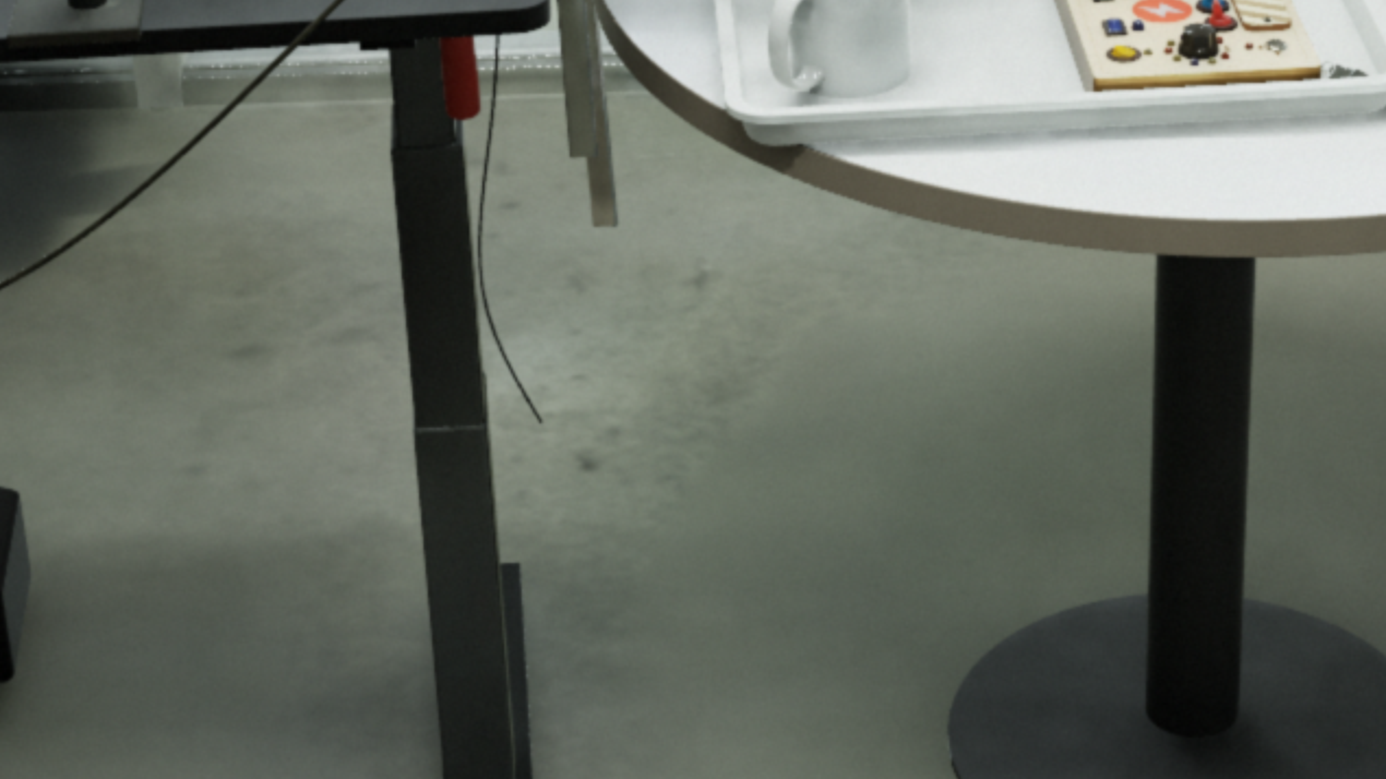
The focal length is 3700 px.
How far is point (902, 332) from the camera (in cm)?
362.9
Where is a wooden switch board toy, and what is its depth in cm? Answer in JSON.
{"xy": [1238, 31], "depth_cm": 244.1}
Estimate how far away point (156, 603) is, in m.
3.255
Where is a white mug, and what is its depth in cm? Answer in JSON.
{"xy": [841, 40], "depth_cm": 241.9}
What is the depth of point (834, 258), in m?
3.764
